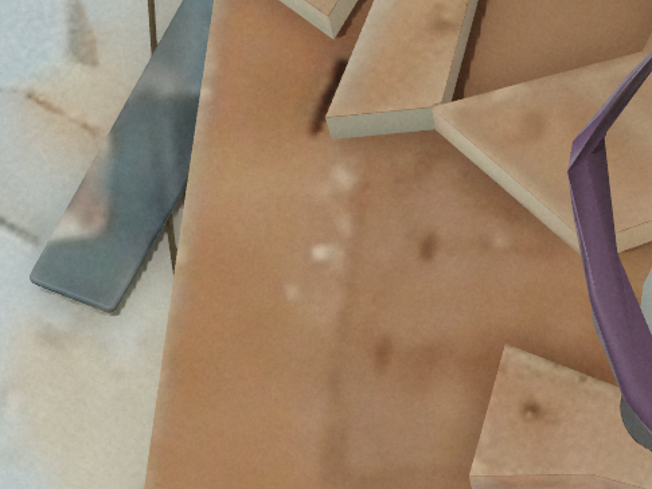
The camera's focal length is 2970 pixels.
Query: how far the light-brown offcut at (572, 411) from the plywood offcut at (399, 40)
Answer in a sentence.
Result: Measured point to point, the light-brown offcut at (572, 411) and the plywood offcut at (399, 40) are 9.3 cm apart.
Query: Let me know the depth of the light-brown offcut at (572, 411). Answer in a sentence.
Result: The distance between the lens and the light-brown offcut at (572, 411) is 61.9 cm.
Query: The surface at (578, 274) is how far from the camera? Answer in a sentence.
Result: The distance between the lens and the surface at (578, 274) is 64.3 cm.
